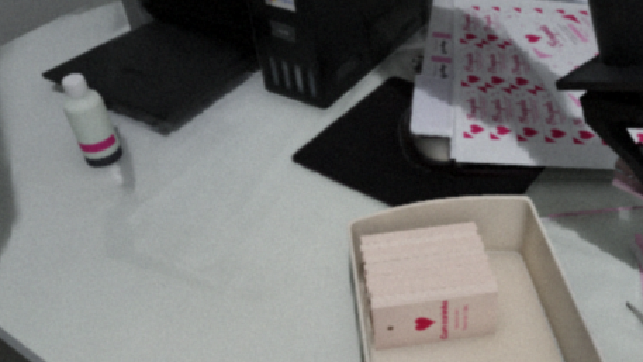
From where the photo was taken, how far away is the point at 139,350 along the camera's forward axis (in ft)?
1.71

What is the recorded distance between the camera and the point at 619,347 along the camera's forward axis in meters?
0.47

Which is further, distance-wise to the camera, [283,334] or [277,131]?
[277,131]

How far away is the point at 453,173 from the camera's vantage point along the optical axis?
2.053 feet

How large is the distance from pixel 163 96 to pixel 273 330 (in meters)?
0.34

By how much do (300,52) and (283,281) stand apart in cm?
26.3

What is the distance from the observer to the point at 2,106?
820mm

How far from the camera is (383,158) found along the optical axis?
2.152 ft

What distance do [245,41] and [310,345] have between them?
460 millimetres

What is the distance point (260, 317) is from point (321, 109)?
287 mm

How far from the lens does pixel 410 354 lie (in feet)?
1.56

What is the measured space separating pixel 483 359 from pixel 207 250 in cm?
25.9

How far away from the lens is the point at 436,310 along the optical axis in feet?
1.50

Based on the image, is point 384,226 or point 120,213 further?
point 120,213

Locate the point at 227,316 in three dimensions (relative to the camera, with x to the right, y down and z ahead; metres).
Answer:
(-0.074, 0.107, 0.534)

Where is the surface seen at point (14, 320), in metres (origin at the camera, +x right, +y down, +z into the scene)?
(-0.246, 0.112, 0.559)

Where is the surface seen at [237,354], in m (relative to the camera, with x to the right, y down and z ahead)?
(-0.062, 0.129, 0.505)

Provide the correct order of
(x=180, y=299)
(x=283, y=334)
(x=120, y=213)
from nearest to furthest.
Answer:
(x=283, y=334)
(x=180, y=299)
(x=120, y=213)

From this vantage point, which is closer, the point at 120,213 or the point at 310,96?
the point at 120,213

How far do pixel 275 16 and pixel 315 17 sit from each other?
52 mm

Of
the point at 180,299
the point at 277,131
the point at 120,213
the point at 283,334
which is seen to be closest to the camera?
the point at 283,334

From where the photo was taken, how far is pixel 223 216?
2.048 ft

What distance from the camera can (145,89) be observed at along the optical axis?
0.76 m
